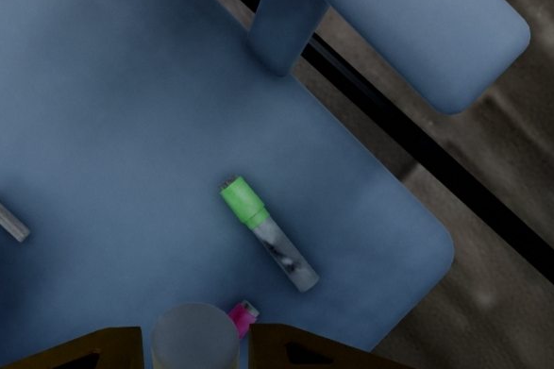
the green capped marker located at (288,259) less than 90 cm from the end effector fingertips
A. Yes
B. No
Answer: A.
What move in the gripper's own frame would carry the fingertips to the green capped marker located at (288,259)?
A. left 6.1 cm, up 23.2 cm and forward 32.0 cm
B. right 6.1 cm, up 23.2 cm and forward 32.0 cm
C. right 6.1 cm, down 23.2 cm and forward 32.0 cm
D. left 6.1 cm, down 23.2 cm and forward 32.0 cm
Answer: C.
